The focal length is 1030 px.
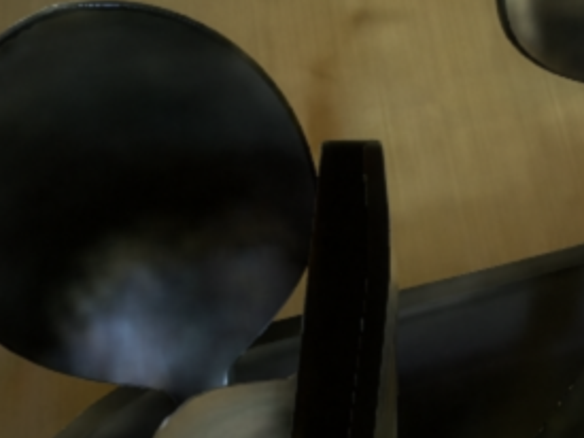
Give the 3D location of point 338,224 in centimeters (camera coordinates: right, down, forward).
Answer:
(0.4, 0.0, 9.1)

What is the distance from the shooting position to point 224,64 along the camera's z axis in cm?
8.6

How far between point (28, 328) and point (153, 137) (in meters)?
0.025

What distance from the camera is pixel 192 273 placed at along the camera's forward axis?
0.373 ft

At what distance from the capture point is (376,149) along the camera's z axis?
3.79 inches

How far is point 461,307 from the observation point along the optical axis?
4.84 inches

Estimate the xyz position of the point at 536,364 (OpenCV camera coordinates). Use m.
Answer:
(0.033, 0.020, 0.139)

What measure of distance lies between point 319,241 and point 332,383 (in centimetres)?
1.4

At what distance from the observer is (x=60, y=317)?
0.110 meters

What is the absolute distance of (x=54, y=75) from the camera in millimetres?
83

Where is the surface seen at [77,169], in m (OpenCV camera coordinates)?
(-0.020, -0.005, 0.098)

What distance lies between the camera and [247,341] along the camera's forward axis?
0.391 feet

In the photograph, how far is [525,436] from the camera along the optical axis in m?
0.162

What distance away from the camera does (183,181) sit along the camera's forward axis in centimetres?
10.4
